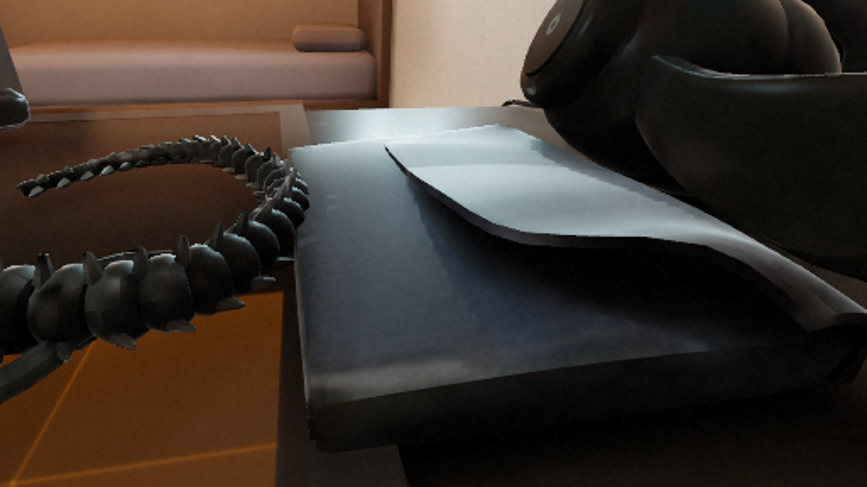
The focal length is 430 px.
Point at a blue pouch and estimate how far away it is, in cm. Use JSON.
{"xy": [637, 281], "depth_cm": 8.7}
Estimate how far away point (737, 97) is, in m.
0.104
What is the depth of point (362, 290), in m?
0.085
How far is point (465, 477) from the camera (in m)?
0.068
